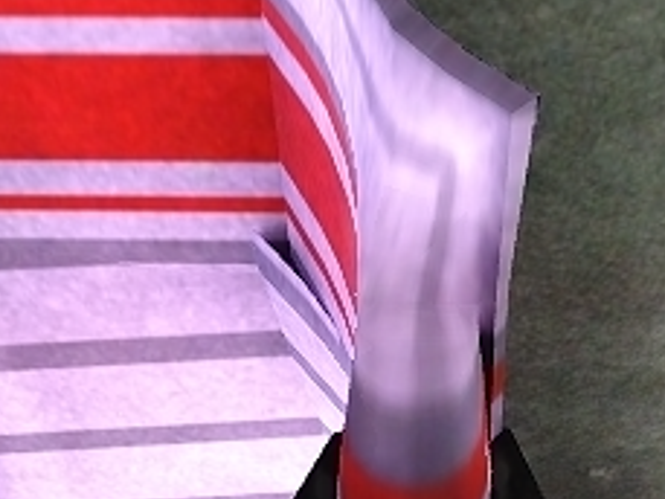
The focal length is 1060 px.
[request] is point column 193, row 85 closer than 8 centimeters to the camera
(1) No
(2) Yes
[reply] 1
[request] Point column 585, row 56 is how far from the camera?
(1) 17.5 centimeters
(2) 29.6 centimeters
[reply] 1
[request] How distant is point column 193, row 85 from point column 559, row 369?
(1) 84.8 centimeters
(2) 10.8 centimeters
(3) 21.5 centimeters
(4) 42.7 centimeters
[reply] 2
